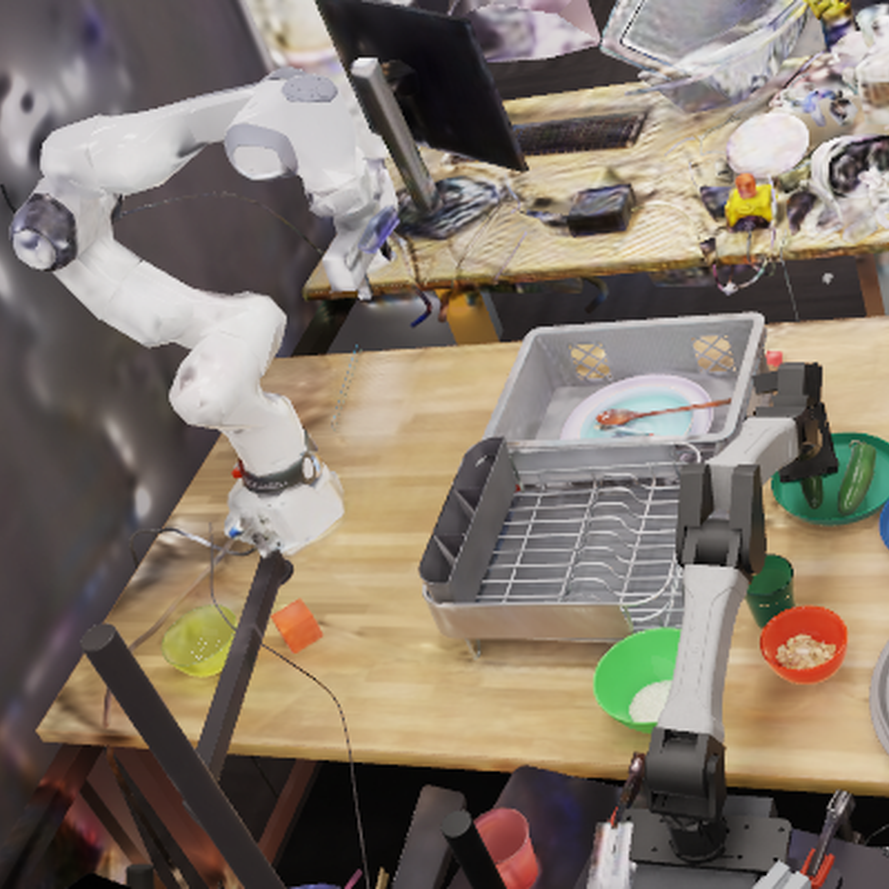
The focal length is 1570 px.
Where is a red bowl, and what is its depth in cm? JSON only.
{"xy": [816, 625], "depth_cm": 203.1}
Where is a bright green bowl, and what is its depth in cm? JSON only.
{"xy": [645, 661], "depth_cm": 207.4}
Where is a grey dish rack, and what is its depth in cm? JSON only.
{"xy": [592, 536], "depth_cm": 229.7}
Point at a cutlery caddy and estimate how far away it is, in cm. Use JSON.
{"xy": [450, 581], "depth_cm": 214.1}
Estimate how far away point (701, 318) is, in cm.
246.0
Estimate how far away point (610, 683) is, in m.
2.051
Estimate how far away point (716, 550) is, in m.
1.808
